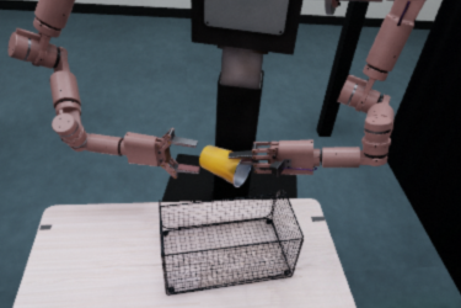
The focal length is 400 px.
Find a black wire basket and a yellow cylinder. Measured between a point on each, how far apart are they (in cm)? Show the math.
Black wire basket: at (194, 290), depth ≈ 96.4 cm
Yellow cylinder: at (207, 159), depth ≈ 99.0 cm
Gap in the image plane ≈ 32.0 cm
Depth gap = 99.0 − 96.4 = 2.6 cm
Total distance = √(gap in the image plane² + depth gap²) = √(32.0² + 2.6²) = 32.1 cm
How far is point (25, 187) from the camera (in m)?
2.053
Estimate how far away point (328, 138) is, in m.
2.634
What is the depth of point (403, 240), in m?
2.041
